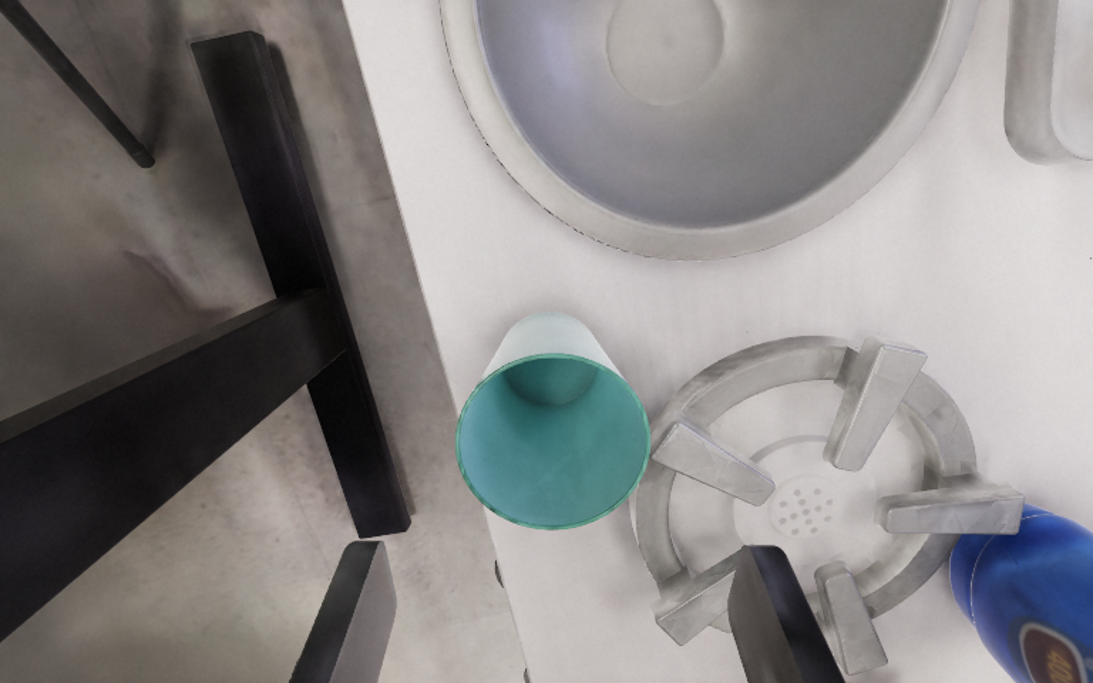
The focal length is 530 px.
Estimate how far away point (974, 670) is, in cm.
24.2
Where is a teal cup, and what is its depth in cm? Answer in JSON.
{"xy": [591, 447], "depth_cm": 16.4}
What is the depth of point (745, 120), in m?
0.219
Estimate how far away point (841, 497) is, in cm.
20.1
